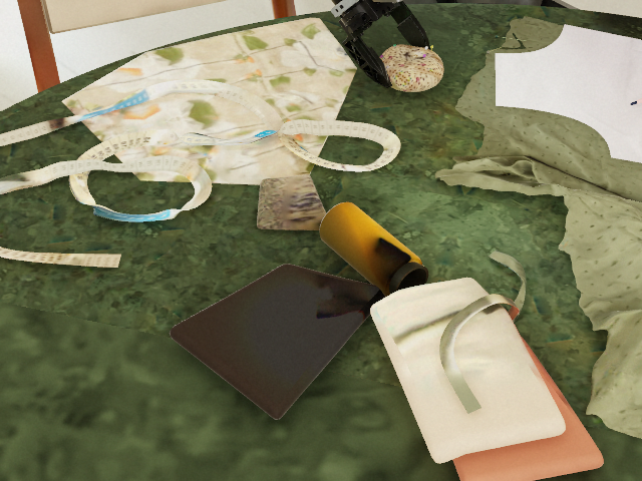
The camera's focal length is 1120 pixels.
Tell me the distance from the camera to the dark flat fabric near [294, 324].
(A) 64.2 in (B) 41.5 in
(B)
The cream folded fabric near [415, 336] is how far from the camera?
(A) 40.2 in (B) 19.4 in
(A)
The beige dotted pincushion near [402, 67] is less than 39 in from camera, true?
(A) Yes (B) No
(B)
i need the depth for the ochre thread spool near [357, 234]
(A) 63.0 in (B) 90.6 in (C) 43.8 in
(C)
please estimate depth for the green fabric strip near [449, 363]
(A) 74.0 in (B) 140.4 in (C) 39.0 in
(C)
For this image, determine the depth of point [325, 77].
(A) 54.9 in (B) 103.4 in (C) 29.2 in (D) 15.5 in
(A)
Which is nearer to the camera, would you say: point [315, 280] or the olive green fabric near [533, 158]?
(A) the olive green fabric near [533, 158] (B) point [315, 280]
(B)
